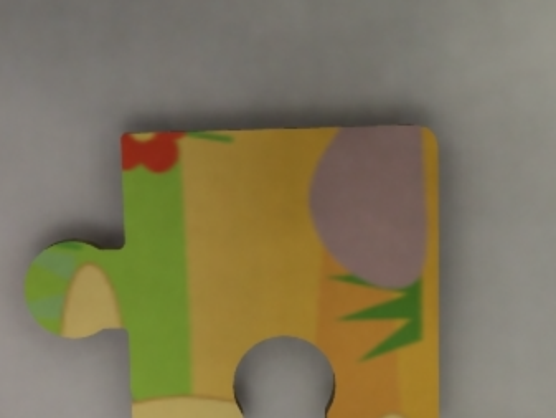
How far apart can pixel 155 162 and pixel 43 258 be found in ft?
0.066

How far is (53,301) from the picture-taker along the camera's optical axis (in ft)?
0.393

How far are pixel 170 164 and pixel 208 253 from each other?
0.52 inches

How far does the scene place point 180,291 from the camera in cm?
12.1

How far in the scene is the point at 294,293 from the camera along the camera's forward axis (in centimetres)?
12.1

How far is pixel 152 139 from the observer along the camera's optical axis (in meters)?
0.117

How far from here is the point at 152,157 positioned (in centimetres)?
11.8

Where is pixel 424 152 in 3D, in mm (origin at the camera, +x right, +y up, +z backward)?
(19, 7, -119)

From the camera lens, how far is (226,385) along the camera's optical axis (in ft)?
0.402

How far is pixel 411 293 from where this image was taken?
122mm

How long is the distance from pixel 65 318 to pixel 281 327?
0.030 metres

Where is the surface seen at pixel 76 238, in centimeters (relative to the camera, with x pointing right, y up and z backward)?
(-2.8, -0.4, -12.1)

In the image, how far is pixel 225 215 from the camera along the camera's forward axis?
0.392ft

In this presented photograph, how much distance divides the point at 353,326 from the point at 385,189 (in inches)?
0.76

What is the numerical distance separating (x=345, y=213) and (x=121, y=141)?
1.25 inches

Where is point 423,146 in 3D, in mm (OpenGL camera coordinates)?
(19, 8, -119)

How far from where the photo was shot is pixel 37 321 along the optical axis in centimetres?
12.0
